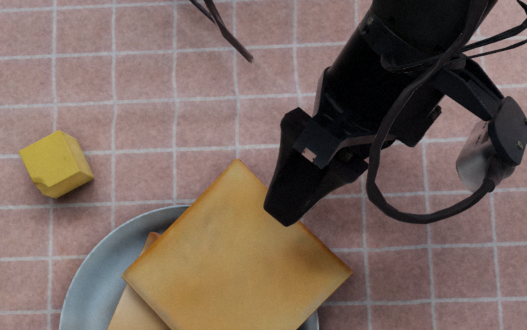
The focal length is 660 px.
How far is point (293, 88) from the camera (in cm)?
49.7
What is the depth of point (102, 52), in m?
0.509
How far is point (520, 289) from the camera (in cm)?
46.7
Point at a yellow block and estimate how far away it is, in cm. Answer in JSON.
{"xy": [54, 163], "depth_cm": 46.3}
